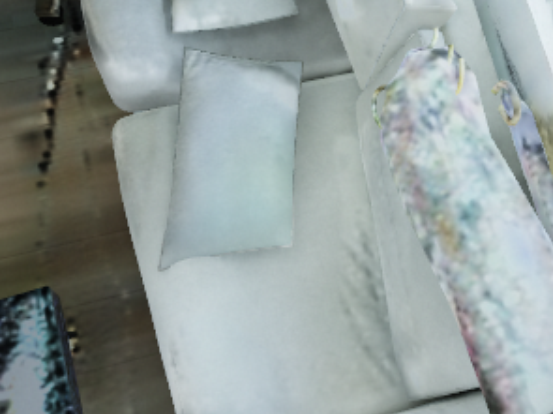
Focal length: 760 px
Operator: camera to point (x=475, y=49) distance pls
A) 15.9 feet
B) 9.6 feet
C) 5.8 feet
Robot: C
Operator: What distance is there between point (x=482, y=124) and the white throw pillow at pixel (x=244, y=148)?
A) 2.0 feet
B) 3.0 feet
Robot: A
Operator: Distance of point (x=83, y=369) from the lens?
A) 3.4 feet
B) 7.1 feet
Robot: B
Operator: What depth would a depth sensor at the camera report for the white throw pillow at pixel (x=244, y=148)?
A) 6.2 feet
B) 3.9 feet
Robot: A
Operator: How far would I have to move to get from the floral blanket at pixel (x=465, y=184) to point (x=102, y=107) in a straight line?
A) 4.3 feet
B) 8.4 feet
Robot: A
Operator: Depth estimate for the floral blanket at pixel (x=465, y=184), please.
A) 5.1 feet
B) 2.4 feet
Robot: A
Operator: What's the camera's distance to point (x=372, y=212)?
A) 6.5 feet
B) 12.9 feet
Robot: A
